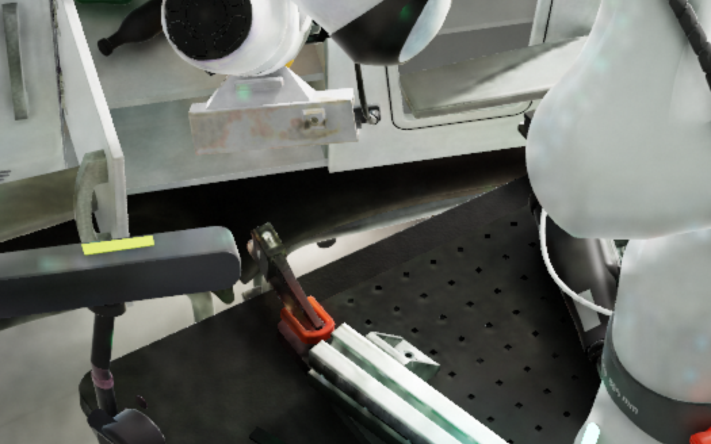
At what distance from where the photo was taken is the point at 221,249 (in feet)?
5.95

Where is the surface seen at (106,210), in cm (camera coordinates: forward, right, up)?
(236.5, -20.9, 1.0)

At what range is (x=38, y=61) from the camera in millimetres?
2473

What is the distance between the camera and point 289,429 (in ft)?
6.87

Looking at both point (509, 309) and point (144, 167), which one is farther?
point (144, 167)

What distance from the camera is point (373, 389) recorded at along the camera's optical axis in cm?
205.6

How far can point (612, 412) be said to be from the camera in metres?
1.91

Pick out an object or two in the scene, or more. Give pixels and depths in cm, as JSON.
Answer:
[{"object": "cabinet door", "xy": [92, 136], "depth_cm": 235.5}, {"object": "dark bottle", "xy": [141, 29], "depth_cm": 257.5}]

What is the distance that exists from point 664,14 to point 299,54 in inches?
36.22

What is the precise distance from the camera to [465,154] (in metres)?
2.75

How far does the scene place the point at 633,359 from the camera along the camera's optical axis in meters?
1.86

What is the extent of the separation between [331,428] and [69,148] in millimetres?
653

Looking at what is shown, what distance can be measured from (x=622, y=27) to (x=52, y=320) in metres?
1.57

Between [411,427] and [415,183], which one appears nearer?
[411,427]

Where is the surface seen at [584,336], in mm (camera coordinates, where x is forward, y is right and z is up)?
(2106, 170, -85)

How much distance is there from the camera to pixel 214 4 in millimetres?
2060

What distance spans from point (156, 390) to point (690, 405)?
449 millimetres

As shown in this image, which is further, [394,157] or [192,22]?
[394,157]
